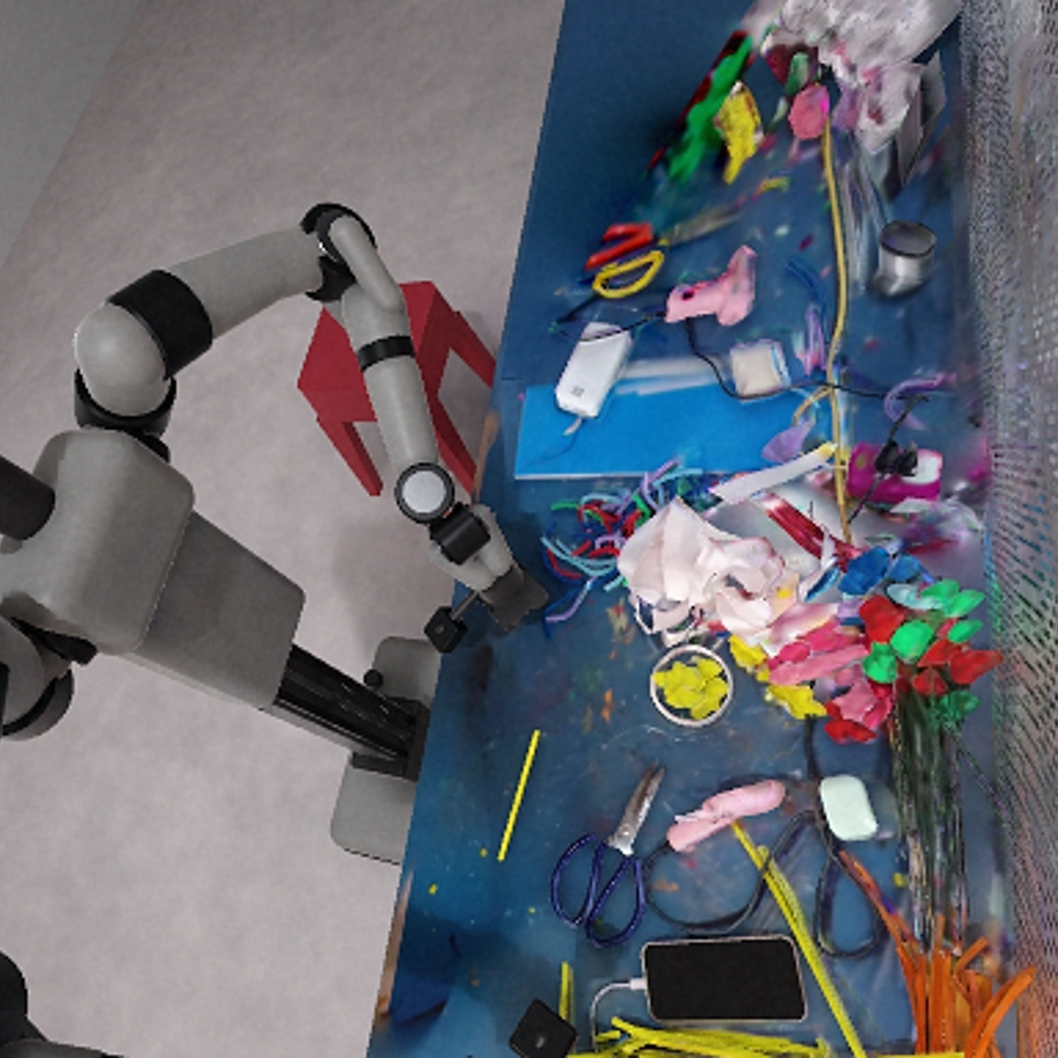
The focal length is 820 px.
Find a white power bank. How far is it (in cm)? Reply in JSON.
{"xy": [590, 384], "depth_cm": 113.3}
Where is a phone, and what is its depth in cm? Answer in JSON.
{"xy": [764, 976], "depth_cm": 79.1}
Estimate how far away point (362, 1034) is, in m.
1.73
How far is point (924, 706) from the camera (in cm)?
81.6
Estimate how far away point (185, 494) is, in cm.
83.5
